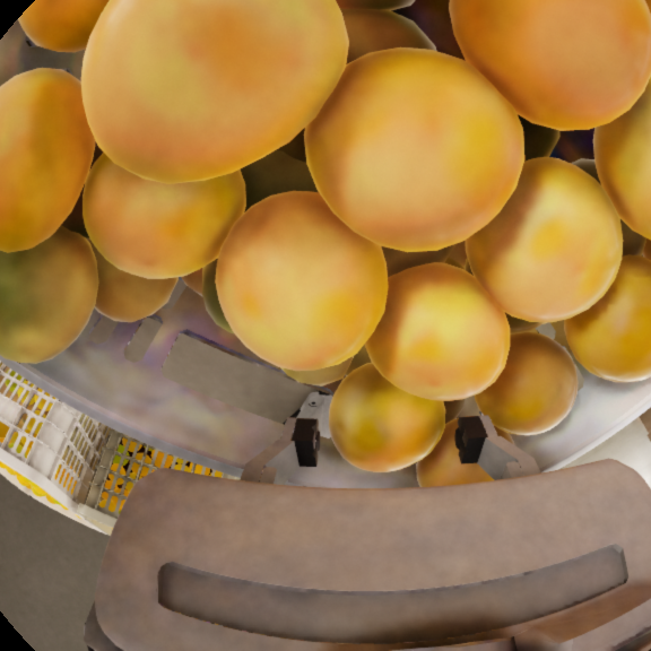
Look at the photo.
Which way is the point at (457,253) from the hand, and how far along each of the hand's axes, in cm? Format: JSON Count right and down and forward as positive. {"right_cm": 4.1, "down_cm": -7.2, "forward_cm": 6.0}
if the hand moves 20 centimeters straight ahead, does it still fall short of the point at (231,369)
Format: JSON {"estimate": true}
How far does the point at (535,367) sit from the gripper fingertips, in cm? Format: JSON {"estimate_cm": 7.9}
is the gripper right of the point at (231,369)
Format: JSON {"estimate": true}
